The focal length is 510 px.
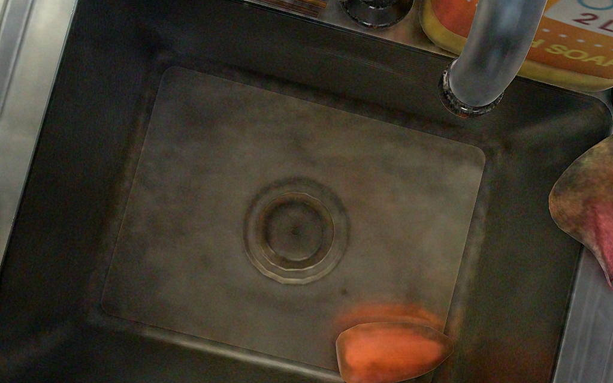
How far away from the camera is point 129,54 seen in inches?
18.73

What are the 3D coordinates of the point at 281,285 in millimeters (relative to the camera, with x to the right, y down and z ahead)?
(-26, 100, 546)

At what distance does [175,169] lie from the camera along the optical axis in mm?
541

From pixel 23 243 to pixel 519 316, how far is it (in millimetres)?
398

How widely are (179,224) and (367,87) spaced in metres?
0.24

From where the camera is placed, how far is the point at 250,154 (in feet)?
1.80

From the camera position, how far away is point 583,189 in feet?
1.18

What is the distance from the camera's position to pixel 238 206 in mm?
546

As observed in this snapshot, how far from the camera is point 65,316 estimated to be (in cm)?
48.7

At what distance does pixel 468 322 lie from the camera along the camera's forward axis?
52.7cm

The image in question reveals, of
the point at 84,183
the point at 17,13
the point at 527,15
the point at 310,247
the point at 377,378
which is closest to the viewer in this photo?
the point at 527,15

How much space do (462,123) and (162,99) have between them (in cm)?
31.7

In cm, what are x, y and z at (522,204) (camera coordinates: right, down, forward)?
(20.3, 1.2, 48.0)

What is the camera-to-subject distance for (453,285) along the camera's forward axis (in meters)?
0.55

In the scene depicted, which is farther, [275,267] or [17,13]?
[275,267]

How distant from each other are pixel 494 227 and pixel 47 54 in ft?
1.41

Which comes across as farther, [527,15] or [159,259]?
[159,259]
